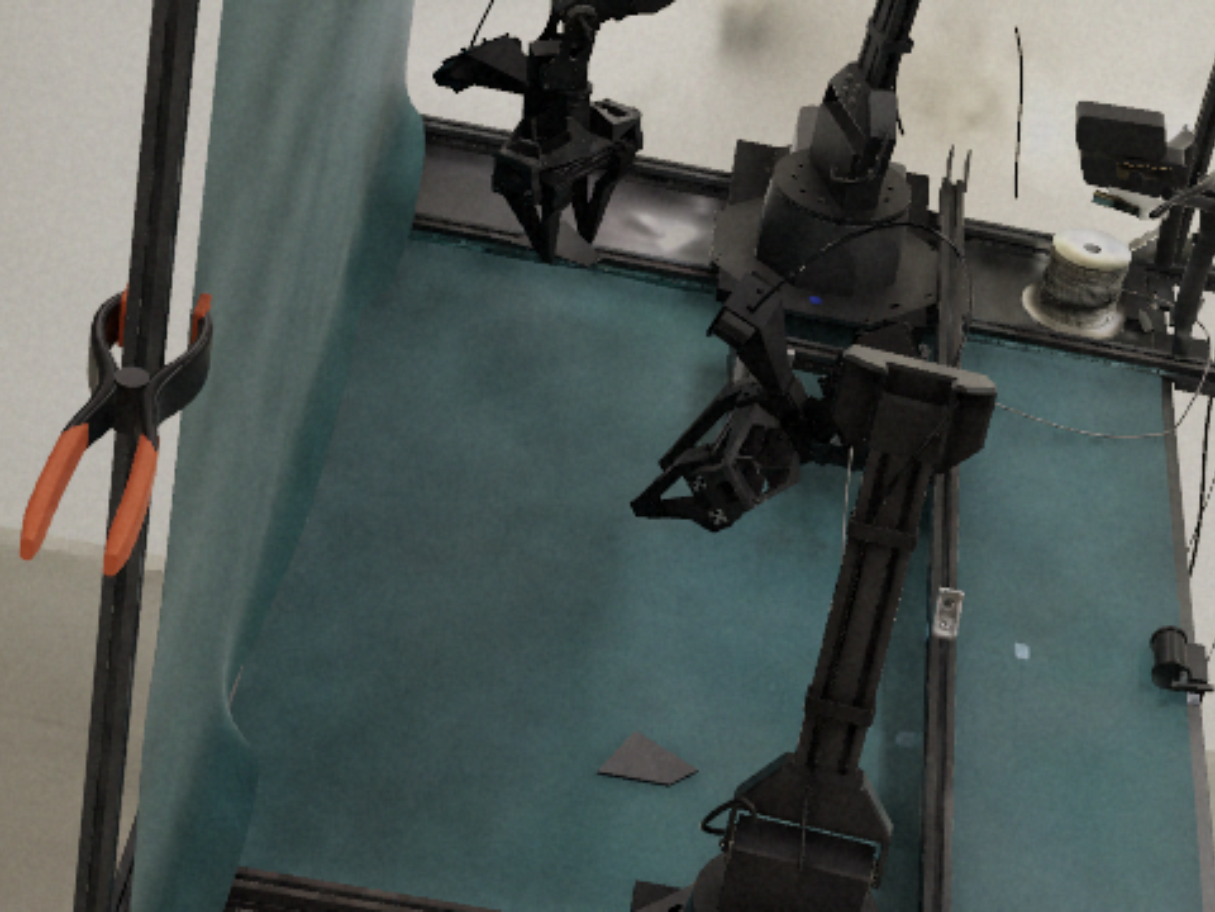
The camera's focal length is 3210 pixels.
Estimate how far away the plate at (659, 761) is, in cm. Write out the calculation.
Real size ≈ 6.1 cm
Edge pixels: (612, 752), (695, 767)
Size in pixels = √((695 − 612)² + (767 − 752)²) = 84 px
Distance from the camera = focal length × real size ÷ size in pixels = 3210 × 6.1 ÷ 84 = 233.1 cm
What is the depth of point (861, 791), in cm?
200.1
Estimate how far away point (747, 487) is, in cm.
232.0
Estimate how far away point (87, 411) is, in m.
1.609
